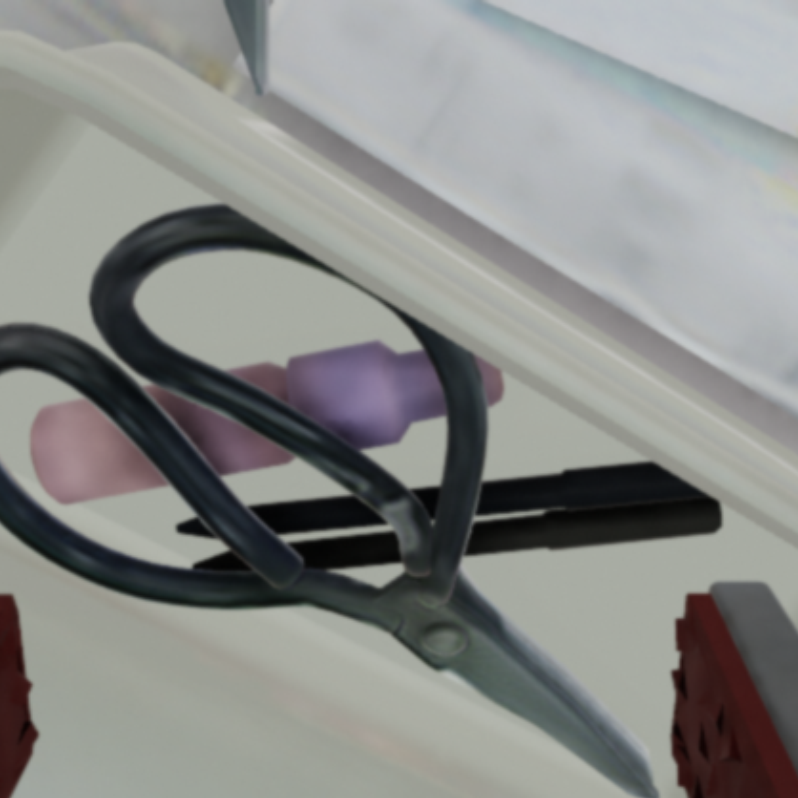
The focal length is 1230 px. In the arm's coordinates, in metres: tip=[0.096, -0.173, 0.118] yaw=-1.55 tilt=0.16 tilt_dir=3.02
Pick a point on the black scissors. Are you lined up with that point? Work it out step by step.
Black scissors: at (443, 606)
Where the gripper would land: (393, 282)
Error right in the picture ≈ 0.009 m
Error up in the picture ≈ -0.117 m
Picture right, in the arm's axes = (cos(yaw), sin(yaw)) = (cos(-1.55), sin(-1.55)) = (0.021, -1.000)
Picture up, in the arm's axes = (-sin(yaw), cos(yaw)) = (1.000, 0.021)
Move = error right * picture right + error up * picture up = 0.009 * (0.021, -1.000) + (-0.117) * (1.000, 0.021) = (-0.117, -0.011) m
New position = tip + move = (0.096, -0.173) + (-0.117, -0.011) = (-0.021, -0.184) m
Length of the move = sqrt((-0.117)^2 + (-0.011)^2) = 0.118 m
Lined up (within 0.02 m)? 0.118 >= 0.02, so no
